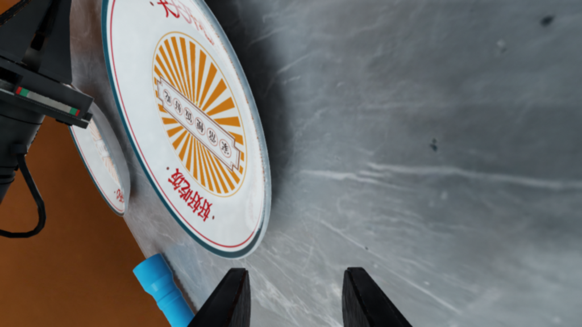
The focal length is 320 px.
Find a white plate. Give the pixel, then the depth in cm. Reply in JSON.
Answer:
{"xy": [154, 61], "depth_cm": 21.3}

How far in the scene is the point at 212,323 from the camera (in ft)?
0.224

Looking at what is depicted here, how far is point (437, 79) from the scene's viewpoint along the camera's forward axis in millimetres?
96

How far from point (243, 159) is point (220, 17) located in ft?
0.240

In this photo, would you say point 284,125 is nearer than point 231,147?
Yes

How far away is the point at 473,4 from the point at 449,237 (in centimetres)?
7.4

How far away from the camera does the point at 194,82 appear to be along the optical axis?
18.6 centimetres

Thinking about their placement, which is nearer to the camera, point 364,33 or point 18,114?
point 364,33

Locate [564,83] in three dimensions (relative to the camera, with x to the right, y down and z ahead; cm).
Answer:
(6.5, -1.9, 7.6)

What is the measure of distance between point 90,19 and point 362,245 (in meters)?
0.310

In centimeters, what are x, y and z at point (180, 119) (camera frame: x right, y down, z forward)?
(-7.5, -3.0, 21.7)

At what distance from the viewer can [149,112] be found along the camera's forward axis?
9.65 inches

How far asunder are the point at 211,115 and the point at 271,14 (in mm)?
73

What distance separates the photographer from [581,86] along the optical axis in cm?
7.4

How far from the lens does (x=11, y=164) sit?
0.785 feet

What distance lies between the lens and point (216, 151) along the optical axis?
0.197 metres

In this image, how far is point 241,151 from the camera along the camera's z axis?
177mm

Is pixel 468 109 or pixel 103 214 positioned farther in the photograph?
pixel 103 214
